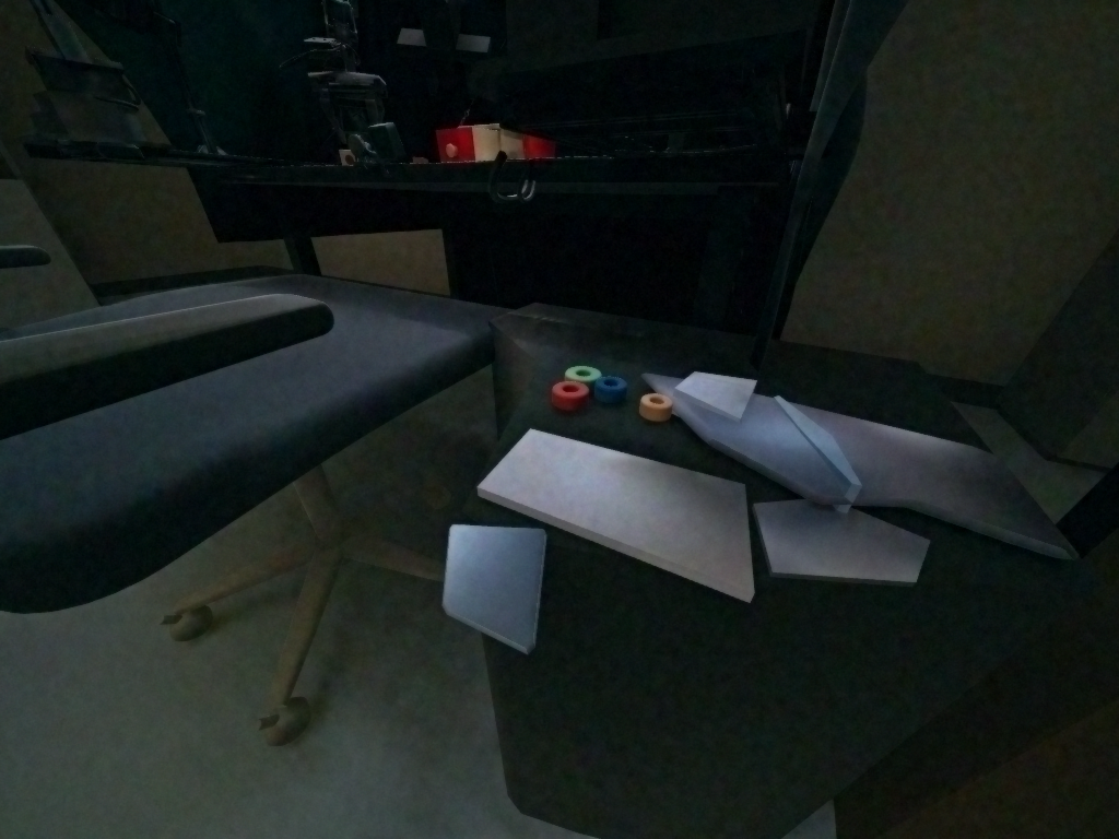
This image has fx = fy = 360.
how long is the long board @ (660, 515) actually, not in the image
In meters, please. Format: JSON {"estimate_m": 0.161}
Camera distance of the long board @ (660, 515) in meters? Format: JSON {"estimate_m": 0.215}
